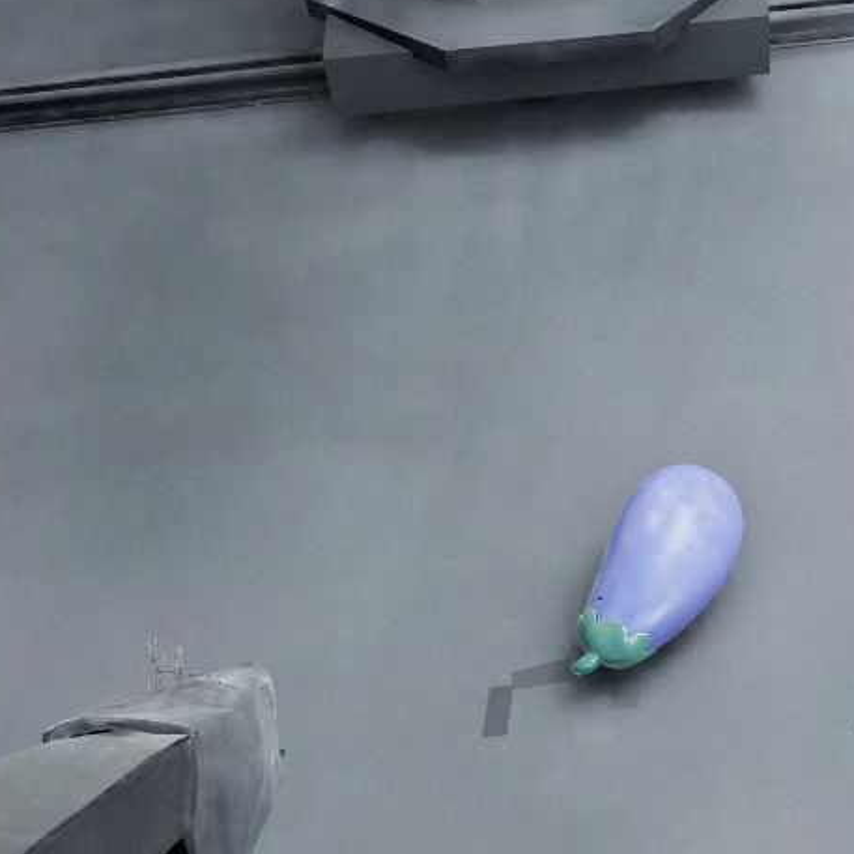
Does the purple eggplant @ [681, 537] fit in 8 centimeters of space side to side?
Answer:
yes
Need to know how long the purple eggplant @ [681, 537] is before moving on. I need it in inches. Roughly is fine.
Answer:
Estimated 3 inches.
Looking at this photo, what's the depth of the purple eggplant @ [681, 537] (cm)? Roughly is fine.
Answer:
I'd say 48 centimeters.
